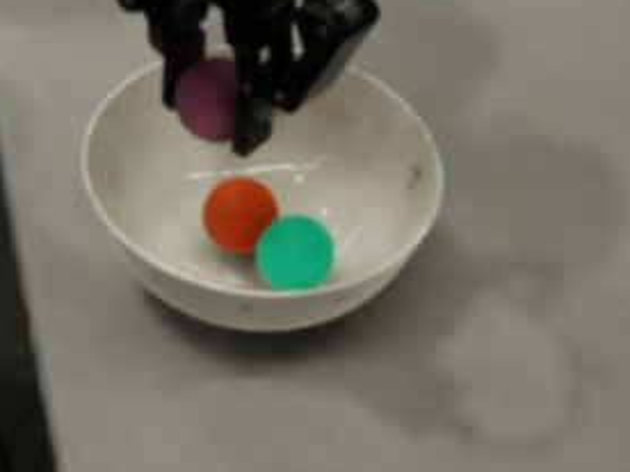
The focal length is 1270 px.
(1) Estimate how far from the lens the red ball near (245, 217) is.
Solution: 25.4in
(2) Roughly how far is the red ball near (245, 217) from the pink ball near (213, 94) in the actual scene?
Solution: 3.8in
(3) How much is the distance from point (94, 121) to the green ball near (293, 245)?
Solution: 4.5in
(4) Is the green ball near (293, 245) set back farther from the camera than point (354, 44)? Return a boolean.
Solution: true
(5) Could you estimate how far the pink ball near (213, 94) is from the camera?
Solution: 22.2in
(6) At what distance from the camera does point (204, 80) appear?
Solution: 22.3in
